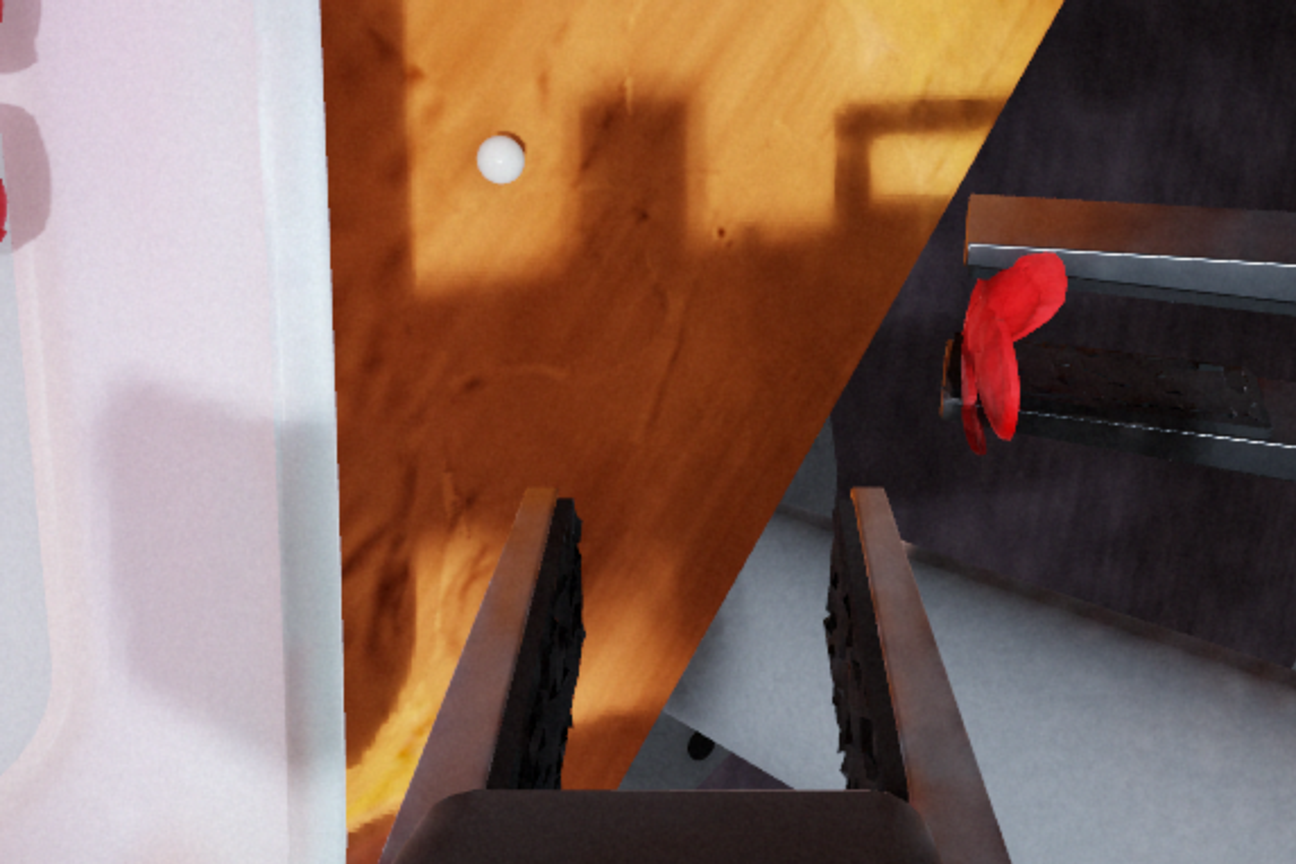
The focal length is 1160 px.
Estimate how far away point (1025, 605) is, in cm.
57.3
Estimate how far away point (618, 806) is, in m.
0.051
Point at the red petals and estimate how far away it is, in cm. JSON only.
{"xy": [1034, 281], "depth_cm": 17.3}
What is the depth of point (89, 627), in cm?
22.5
